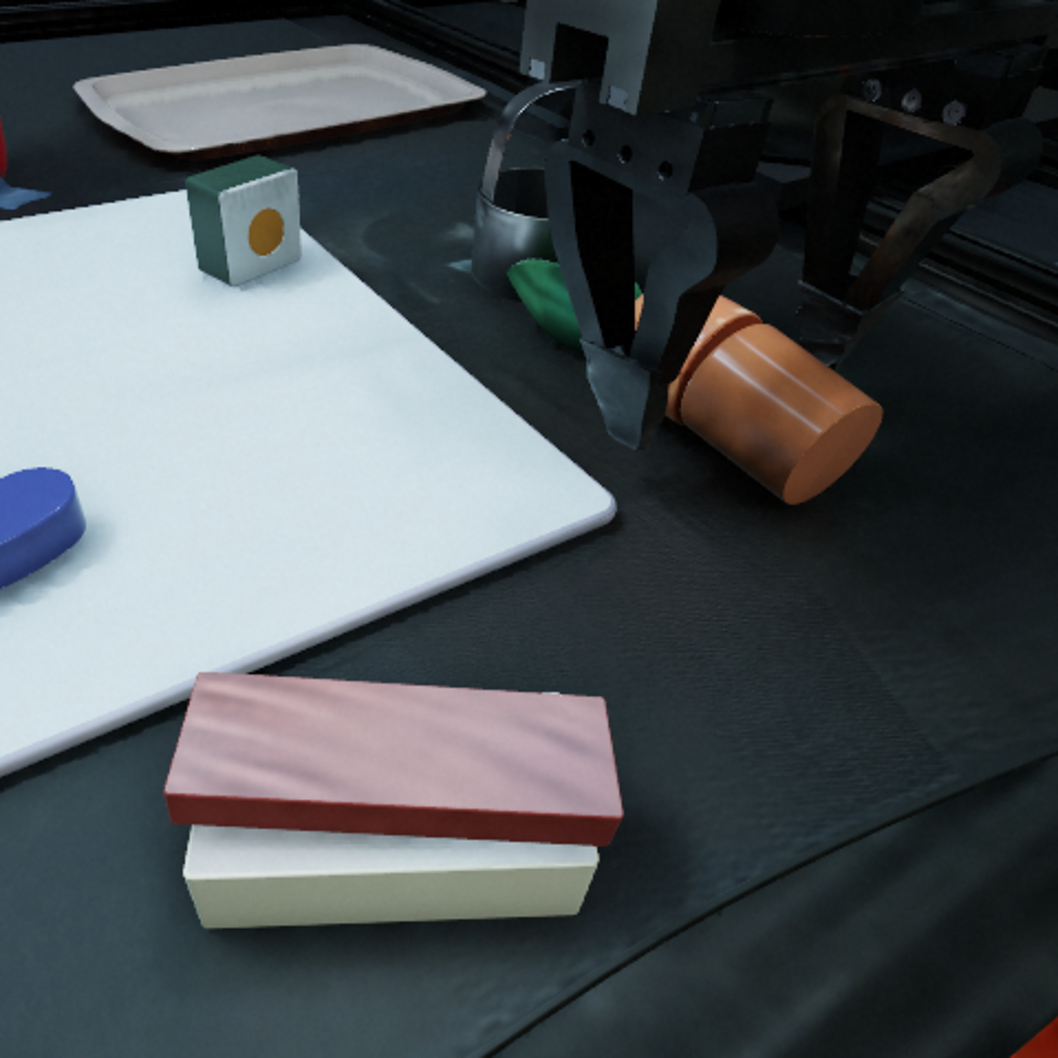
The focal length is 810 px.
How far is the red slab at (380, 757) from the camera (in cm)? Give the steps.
True span ≈ 7.4 cm
Endpoints: (176, 747), (616, 770)
Apparent span = √((616 - 176)² + (770 - 747)²) = 441 px
Depth = focal length × true span / apparent span = 810 × 7.4 / 441 = 13.6 cm
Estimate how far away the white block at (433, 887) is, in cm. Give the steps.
True span ≈ 6.9 cm
Endpoints: (185, 875), (583, 895)
Apparent span = √((583 - 185)² + (895 - 875)²) = 399 px
Depth = focal length × true span / apparent span = 810 × 6.9 / 399 = 14.0 cm
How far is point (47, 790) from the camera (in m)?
0.165
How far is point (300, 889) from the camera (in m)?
0.137
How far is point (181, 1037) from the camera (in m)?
0.134
